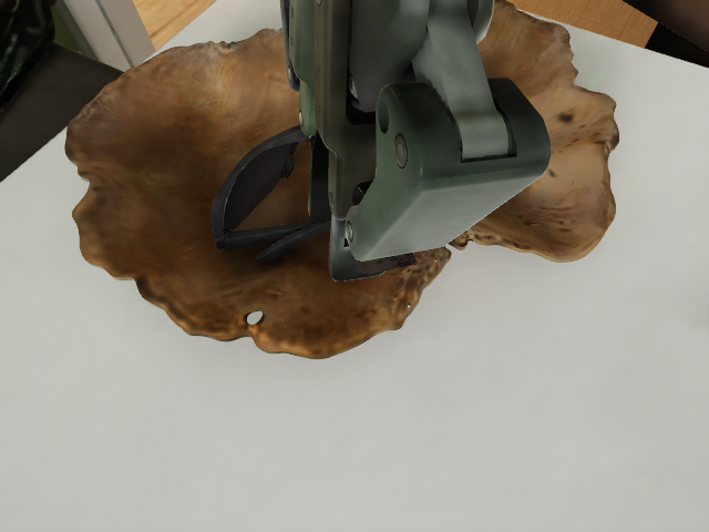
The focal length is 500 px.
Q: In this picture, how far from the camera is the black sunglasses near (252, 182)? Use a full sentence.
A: The black sunglasses near (252, 182) sits 11 inches from the camera.
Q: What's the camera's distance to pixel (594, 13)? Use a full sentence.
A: Measured from the camera, pixel (594, 13) is 60 inches away.
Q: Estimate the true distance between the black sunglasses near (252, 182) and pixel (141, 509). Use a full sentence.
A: In the real scene, the black sunglasses near (252, 182) and pixel (141, 509) are separated by 7 inches, point to point.
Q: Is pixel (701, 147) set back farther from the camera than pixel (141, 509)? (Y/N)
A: Y.
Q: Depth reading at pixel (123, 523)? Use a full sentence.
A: From the viewpoint of this photo, pixel (123, 523) is 9 inches away.
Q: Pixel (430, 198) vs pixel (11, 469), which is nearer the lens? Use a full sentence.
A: In this photo, of pixel (430, 198) and pixel (11, 469), the one closer to the camera is pixel (430, 198).
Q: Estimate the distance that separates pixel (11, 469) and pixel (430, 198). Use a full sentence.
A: The distance separating pixel (11, 469) and pixel (430, 198) is roughly 10 inches.
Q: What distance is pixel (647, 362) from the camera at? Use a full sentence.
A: From where the picture was taken, pixel (647, 362) is about 10 inches away.
